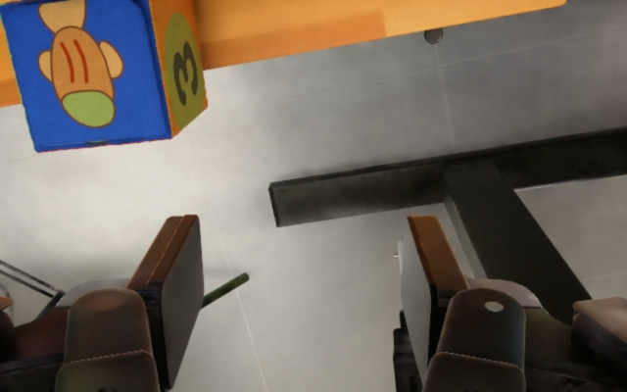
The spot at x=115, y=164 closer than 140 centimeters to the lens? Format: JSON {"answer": true}
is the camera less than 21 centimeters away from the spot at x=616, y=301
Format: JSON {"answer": true}
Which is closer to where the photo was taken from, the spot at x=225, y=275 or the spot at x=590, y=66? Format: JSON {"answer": "spot at x=590, y=66"}
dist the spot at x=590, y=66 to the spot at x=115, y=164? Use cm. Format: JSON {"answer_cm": 74.7}
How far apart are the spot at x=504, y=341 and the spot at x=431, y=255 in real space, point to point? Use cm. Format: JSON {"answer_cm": 3.4}
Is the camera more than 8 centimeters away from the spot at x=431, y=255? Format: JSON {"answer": true}
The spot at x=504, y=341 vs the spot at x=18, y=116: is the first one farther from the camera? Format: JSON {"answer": false}
